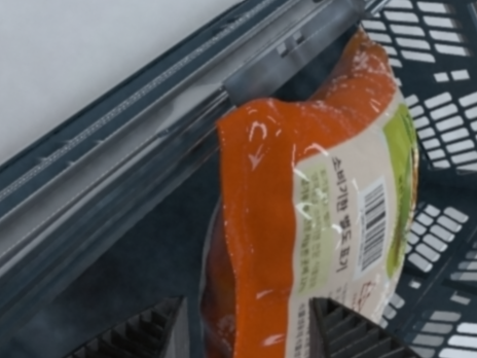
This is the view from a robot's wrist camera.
Question: Depth estimate for the surface at 61,115, please. Measure in millimetres. Digits only.
Answer: 266

Question: Required end-effector translation to the surface at 402,92 (millimetres)?
Answer: 93 to the right / 36 up / 221 forward

Question: What's the left-right and up-down distance between where the gripper is pointing and the surface at 61,115 (millimetres)?
Answer: 101 to the left / 36 up

